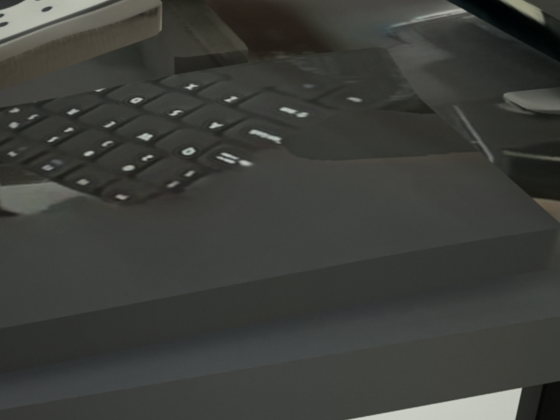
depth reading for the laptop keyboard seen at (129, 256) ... 31.9 cm.
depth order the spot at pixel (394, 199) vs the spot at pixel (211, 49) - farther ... The spot at pixel (211, 49).
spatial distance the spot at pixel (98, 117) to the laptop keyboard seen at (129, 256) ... 9.2 cm.
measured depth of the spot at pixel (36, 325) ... 29.4 cm.
